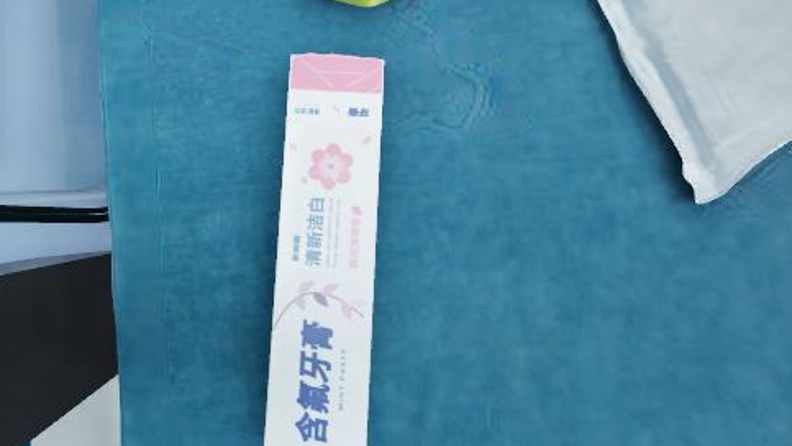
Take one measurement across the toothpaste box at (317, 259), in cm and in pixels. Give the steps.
True size ≈ 5.5 cm
Edge pixels: (277, 257), (375, 263)
Apparent size = √((375 - 277)² + (263 - 257)²) = 98 px
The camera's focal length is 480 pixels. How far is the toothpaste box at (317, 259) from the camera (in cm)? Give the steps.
Depth = focal length · true size / apparent size = 480 · 5.5 / 98 = 26.9 cm
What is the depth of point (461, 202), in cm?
31.5
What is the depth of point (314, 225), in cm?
27.2
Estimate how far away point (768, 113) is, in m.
0.29
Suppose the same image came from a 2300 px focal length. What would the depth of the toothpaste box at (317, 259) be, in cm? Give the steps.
Depth = focal length · true size / apparent size = 2300 · 5.5 / 98 = 129.1 cm
